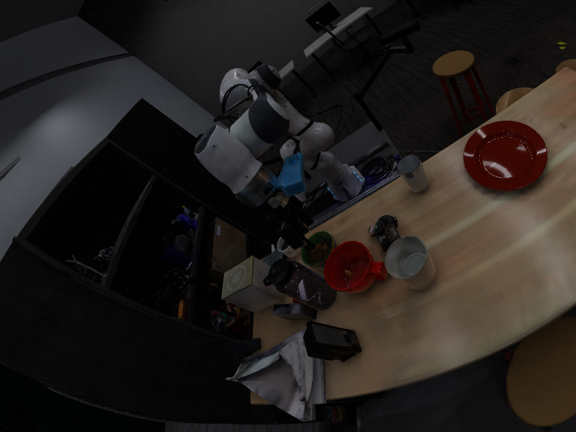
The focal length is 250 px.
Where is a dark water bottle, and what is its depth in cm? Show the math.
Location: (312, 289)
Endpoints: (300, 302), (316, 273)
Size in the image = √((316 - 300)² + (302 - 273)²) = 33 px
Actual size ≈ 8.7 cm
Depth = focal length · actual size / size in the image = 250 · 8.7 / 33 = 65.9 cm
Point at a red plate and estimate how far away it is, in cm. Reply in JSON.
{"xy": [500, 142], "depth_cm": 53.1}
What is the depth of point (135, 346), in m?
0.706
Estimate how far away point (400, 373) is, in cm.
45.3
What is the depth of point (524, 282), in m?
0.354
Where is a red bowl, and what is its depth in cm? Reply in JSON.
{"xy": [349, 256], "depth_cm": 71.2}
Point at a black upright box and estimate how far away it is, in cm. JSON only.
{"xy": [340, 339], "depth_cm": 53.4}
